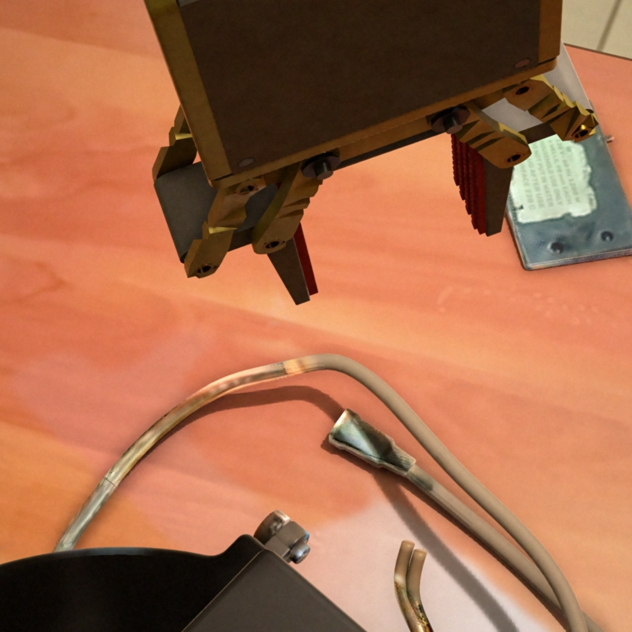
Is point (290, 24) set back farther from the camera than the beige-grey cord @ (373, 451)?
No.

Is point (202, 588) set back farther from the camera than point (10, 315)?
No.

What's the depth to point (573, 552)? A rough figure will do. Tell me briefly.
89 centimeters, roughly.

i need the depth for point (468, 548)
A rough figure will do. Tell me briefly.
Estimated at 89 centimeters.

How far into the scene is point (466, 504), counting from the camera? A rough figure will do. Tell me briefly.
It's roughly 90 centimeters from the lens.

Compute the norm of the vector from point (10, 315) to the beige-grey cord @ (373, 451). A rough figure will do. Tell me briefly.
Somewhere around 18 centimeters.

